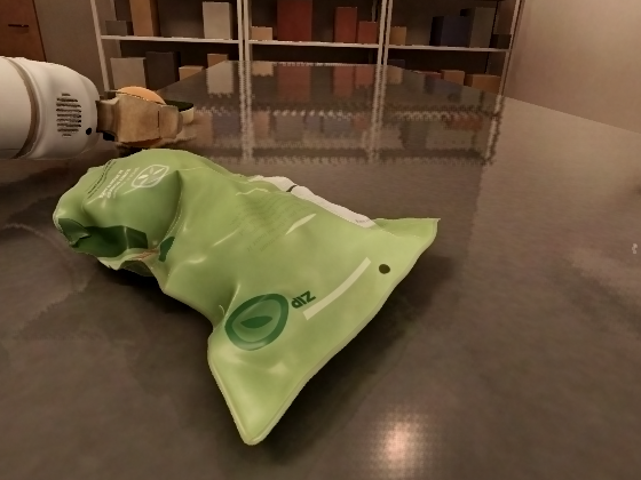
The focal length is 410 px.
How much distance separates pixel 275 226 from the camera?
0.177 meters

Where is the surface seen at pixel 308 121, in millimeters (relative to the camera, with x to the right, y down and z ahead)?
(-20, -196, 663)

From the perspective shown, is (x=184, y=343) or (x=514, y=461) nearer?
(x=514, y=461)

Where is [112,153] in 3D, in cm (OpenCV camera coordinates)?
(-23.5, -9.9, 45.7)

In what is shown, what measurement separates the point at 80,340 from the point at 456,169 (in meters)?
0.384

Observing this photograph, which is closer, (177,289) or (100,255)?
(177,289)

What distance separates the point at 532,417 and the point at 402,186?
258 mm

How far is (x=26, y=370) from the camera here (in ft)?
0.565

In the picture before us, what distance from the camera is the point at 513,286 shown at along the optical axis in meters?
0.243

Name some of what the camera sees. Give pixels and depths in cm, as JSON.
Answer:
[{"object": "green bag", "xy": [260, 269], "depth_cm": 16.5}]

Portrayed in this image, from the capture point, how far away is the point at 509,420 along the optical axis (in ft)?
0.527

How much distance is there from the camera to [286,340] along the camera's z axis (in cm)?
14.8

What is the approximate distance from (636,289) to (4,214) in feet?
1.399

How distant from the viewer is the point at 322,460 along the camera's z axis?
144 millimetres

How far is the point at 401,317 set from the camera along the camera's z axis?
0.699 ft

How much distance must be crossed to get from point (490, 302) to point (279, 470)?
5.62 inches

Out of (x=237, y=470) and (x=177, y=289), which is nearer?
(x=237, y=470)

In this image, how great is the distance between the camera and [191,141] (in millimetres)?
521
